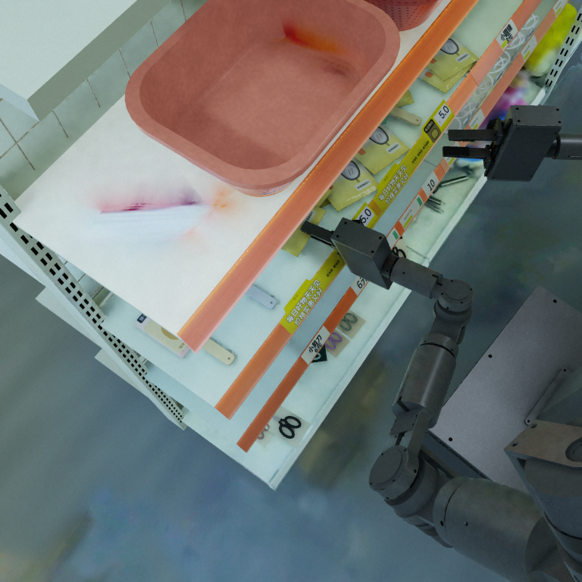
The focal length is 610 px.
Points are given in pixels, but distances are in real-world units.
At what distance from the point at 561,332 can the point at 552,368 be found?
10.7cm

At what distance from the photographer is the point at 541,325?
5.245 ft

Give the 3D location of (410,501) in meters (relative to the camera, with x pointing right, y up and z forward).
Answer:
(0.163, -0.287, 0.832)

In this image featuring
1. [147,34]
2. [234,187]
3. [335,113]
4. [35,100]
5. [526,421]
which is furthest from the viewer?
[526,421]

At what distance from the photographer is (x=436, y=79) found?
51.85 inches

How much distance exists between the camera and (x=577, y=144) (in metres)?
1.09

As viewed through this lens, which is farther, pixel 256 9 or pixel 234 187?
pixel 256 9

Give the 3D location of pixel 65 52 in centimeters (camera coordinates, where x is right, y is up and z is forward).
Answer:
(-14.0, 14.8, 37.8)

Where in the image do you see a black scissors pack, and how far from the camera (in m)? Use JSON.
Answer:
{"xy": [295, 427], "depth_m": 1.801}

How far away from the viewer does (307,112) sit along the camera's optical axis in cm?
82.5

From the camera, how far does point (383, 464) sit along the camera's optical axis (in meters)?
0.87

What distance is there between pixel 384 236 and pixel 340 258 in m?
0.15

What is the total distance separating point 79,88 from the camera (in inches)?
34.25

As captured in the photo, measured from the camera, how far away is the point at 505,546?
2.093 feet

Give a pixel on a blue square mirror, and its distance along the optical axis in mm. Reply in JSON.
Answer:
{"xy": [272, 301], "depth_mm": 1115}

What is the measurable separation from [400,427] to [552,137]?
57.5 cm

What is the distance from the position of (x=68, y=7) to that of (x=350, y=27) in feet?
1.65

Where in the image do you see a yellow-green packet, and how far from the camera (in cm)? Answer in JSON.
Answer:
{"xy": [440, 84], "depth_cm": 131.2}

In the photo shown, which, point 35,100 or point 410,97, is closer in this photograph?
point 35,100

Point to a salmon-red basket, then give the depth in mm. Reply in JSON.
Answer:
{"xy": [247, 62], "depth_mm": 864}

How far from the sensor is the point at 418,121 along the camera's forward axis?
1.27 meters
